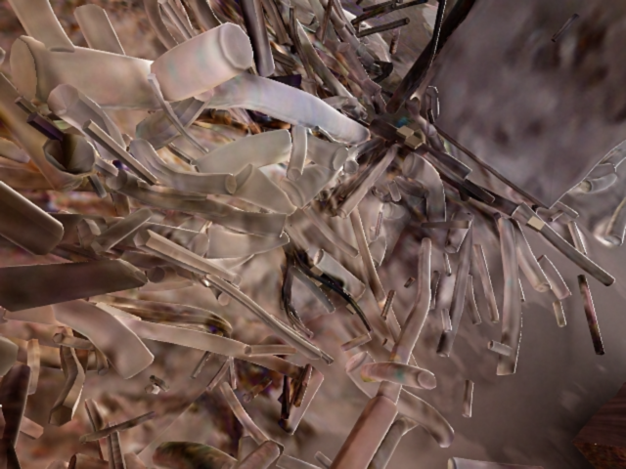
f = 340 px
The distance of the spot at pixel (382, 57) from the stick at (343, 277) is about 24.3 centimeters.
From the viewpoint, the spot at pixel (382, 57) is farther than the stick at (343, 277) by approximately 14.9 centimeters.
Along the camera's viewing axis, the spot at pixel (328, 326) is 18.1 centimeters out.
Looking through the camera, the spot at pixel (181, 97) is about 7.8 centimeters away.
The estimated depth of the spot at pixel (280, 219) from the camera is 11.4 centimeters.
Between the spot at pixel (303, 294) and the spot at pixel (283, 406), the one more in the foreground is the spot at pixel (283, 406).
